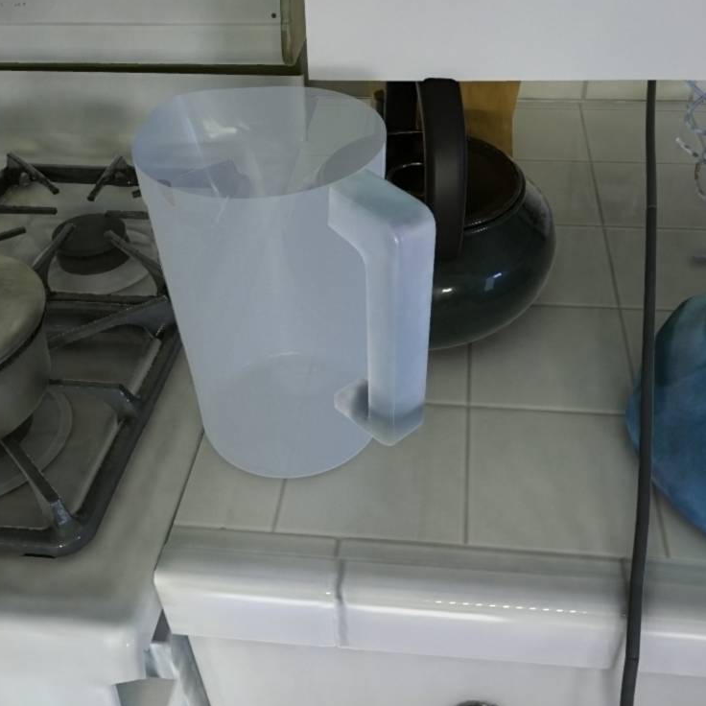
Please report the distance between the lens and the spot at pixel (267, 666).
20.8 inches

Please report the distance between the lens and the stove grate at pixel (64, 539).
18.8 inches

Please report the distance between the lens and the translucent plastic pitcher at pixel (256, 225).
15.1 inches

